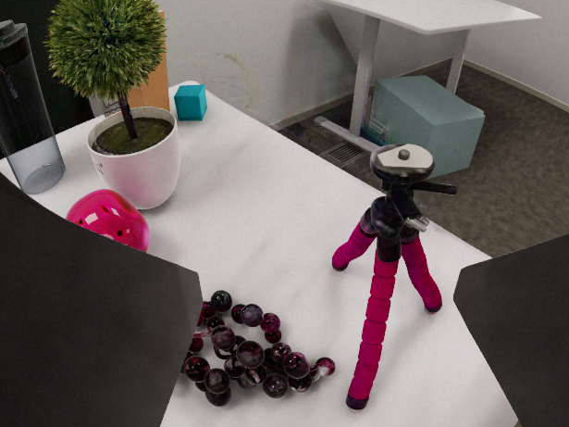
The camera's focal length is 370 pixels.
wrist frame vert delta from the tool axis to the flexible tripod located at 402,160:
0.6 cm up
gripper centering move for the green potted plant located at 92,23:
16.6 cm to the left, 8.7 cm up
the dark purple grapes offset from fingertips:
4.5 cm to the left, 12.3 cm down, 7.5 cm forward
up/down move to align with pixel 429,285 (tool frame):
10.5 cm down
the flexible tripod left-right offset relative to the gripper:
4.3 cm to the right
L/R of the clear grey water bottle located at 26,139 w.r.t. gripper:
Left
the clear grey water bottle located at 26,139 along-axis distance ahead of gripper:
25.6 cm
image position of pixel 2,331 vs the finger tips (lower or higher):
Lower
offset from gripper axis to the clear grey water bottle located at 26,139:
32.2 cm to the left, 2.2 cm down
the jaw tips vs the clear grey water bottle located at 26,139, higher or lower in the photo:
Lower
